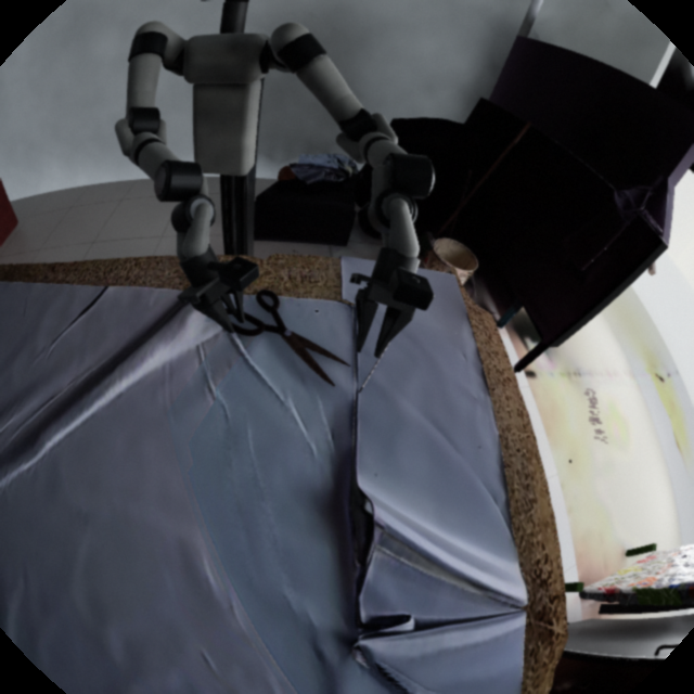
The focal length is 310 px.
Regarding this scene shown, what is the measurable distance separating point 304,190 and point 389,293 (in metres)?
1.70

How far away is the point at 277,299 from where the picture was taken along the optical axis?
1.831 feet

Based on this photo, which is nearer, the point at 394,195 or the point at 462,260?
the point at 394,195

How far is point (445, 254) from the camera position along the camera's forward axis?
6.213ft

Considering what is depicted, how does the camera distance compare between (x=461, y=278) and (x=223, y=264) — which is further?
(x=461, y=278)

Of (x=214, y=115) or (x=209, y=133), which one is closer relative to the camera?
(x=214, y=115)

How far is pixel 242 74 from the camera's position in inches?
18.56

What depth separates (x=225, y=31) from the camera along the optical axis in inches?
15.62

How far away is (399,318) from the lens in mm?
392

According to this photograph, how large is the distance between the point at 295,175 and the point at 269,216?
32.0cm

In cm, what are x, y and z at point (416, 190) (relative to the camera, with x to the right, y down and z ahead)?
(9.3, -20.9, 36.6)

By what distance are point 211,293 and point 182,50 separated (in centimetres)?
65.3

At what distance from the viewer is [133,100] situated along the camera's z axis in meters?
0.37

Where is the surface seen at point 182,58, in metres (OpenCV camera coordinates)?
(-0.388, -0.683, 0.418)

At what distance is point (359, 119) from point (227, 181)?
0.57 meters

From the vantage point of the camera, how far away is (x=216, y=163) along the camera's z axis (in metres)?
0.69

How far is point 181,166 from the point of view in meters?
0.34
